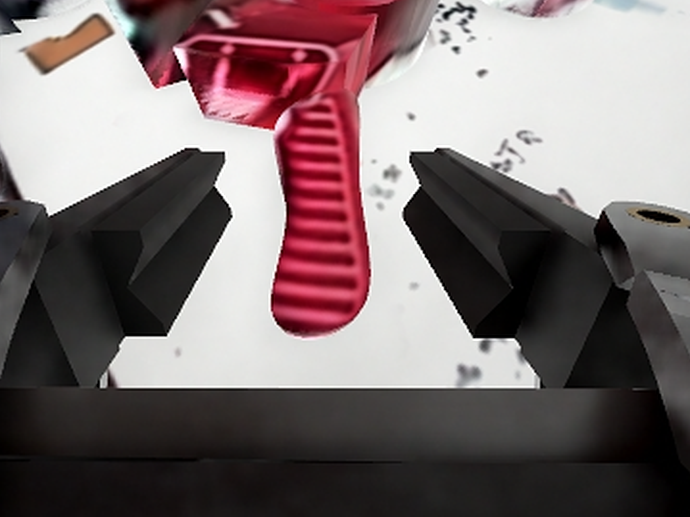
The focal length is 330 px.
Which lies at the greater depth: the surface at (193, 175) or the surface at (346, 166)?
The surface at (346, 166)
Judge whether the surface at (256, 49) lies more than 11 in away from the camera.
Nope
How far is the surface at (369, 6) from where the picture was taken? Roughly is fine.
5 in
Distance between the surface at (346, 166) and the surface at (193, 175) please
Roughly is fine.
3 in
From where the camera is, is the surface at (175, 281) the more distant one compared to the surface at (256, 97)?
Nope
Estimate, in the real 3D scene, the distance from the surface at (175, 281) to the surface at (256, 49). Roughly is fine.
5 in
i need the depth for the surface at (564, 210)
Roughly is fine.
2 in
